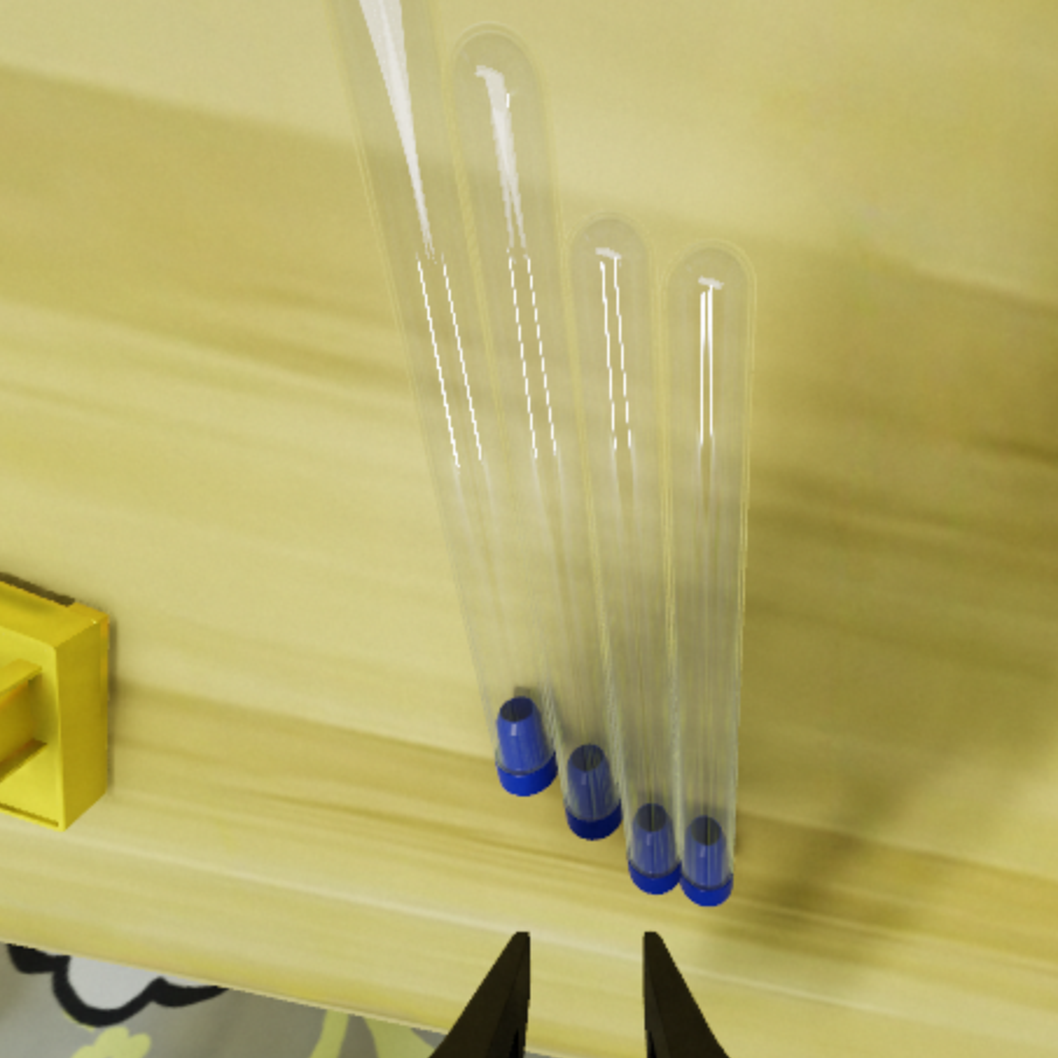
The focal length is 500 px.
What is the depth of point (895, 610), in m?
0.115
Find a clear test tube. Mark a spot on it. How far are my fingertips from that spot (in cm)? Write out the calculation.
Where the fingertips would meet: pixel (586, 955), depth ≈ 10.7 cm
Clear test tube: pixel (708, 302), depth ≈ 7.6 cm
Ahead = object depth - fingertip depth = 7.6 - 10.7 = -3.1 cm
Right of the fingertips ≈ 1.9 cm
Down from the fingertips ≈ -12.4 cm
Distance = √(ahead² + right² + down²) = √((-3.1)² + 1.9² + (-12.4)²) = 12.9 cm
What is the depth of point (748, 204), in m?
0.084
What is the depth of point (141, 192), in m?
0.091
